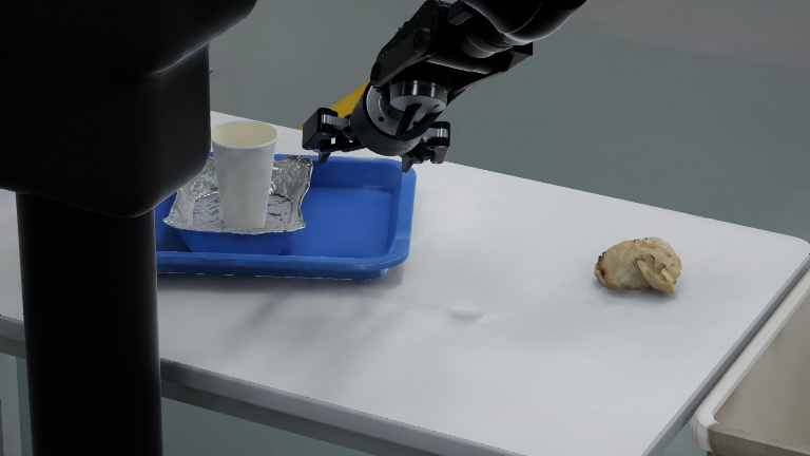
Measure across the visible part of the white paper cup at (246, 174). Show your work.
Actual size ~ 6.1 cm
Opposite edges: (216, 174), (271, 174)
Size in the image = 271 - 216 = 55 px
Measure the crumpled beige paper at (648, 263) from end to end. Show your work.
Actual size ~ 8.9 cm
Opposite edges: (598, 260), (681, 266)
Size in the image = sqrt((681 - 598)**2 + (266 - 260)**2) = 83 px
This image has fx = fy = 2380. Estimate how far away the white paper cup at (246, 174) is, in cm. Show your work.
Distance from the camera = focal length * actual size / size in the image = 2380 * 6.1 / 55 = 264.0 cm
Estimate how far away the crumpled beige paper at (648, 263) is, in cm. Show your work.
Distance from the camera = focal length * actual size / size in the image = 2380 * 8.9 / 83 = 255.2 cm
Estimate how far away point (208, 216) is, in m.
2.701
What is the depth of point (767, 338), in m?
2.473
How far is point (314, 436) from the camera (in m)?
2.410
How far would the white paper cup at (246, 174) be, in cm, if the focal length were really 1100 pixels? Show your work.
Distance from the camera = focal length * actual size / size in the image = 1100 * 6.1 / 55 = 122.0 cm
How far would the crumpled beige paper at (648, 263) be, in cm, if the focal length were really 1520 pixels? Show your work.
Distance from the camera = focal length * actual size / size in the image = 1520 * 8.9 / 83 = 163.0 cm
